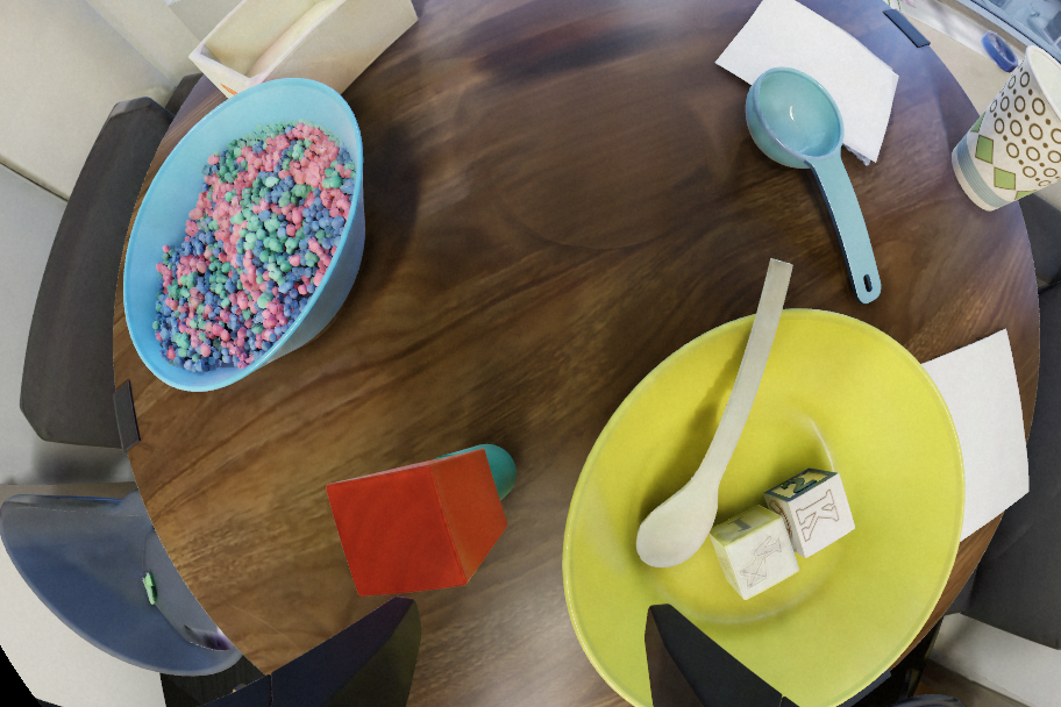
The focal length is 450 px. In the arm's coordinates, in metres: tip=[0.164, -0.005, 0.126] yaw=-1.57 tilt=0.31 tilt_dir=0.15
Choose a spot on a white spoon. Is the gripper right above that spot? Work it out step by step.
White spoon: at (699, 501)
Where the gripper would land: (561, 507)
Error right in the image ≈ 0.062 m
Error up in the image ≈ 0.004 m
Image right, in the arm's axes = (cos(yaw), sin(yaw)) = (cos(-1.57), sin(-1.57)) = (0.001, -1.000)
Image up, in the arm's axes = (-sin(yaw), cos(yaw)) = (1.000, 0.001)
Move = error right × image right + error up × image up = 0.062 × (0.001, -1.000) + 0.004 × (1.000, 0.001) = (0.004, -0.062) m
Goal = tip + move = (0.164, -0.005) + (0.004, -0.062) = (0.168, -0.067) m
Distance to move = √(0.004² + (-0.062)²) = 0.062 m
Lined up (within 0.02 m)? 0.062 ≥ 0.02, so no
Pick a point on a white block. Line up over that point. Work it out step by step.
White block: at (750, 542)
Where the gripper would land: (561, 507)
Error right in the image ≈ 0.082 m
Error up in the image ≈ -0.013 m
Image right, in the arm's axes = (cos(yaw), sin(yaw)) = (cos(-1.57), sin(-1.57)) = (0.001, -1.000)
Image up, in the arm's axes = (-sin(yaw), cos(yaw)) = (1.000, 0.001)
Move = error right × image right + error up × image up = 0.082 × (0.001, -1.000) + (-0.013) × (1.000, 0.001) = (-0.013, -0.082) m
Goal = tip + move = (0.164, -0.005) + (-0.013, -0.082) = (0.151, -0.087) m
Distance to move = √((-0.013)² + (-0.082)²) = 0.083 m
Lined up to begin with (within 0.02 m)? 0.083 ≥ 0.02, so no
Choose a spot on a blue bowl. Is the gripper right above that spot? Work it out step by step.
Blue bowl: at (170, 200)
Where the gripper would land: (561, 507)
Error right in the image ≈ -0.243 m
Error up in the image ≈ 0.157 m
Image right, in the arm's axes = (cos(yaw), sin(yaw)) = (cos(-1.57), sin(-1.57)) = (0.001, -1.000)
Image up, in the arm's axes = (-sin(yaw), cos(yaw)) = (1.000, 0.001)
Move = error right × image right + error up × image up = -0.243 × (0.001, -1.000) + 0.157 × (1.000, 0.001) = (0.157, 0.243) m
Goal = tip + move = (0.164, -0.005) + (0.157, 0.243) = (0.321, 0.238) m
Distance to move = √(0.157² + 0.243²) = 0.289 m
Lined up (within 0.02 m)? 0.289 ≥ 0.02, so no
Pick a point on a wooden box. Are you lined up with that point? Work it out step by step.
Wooden box: at (297, 26)
Where the gripper would land: (561, 507)
Error right in the image ≈ -0.231 m
Error up in the image ≈ 0.353 m
Image right, in the arm's axes = (cos(yaw), sin(yaw)) = (cos(-1.57), sin(-1.57)) = (0.001, -1.000)
Image up, in the arm's axes = (-sin(yaw), cos(yaw)) = (1.000, 0.001)
Move = error right × image right + error up × image up = -0.231 × (0.001, -1.000) + 0.353 × (1.000, 0.001) = (0.353, 0.231) m
Goal = tip + move = (0.164, -0.005) + (0.353, 0.231) = (0.517, 0.226) m
Distance to move = √(0.353² + 0.231²) = 0.422 m
Lined up (within 0.02 m)? 0.422 ≥ 0.02, so no
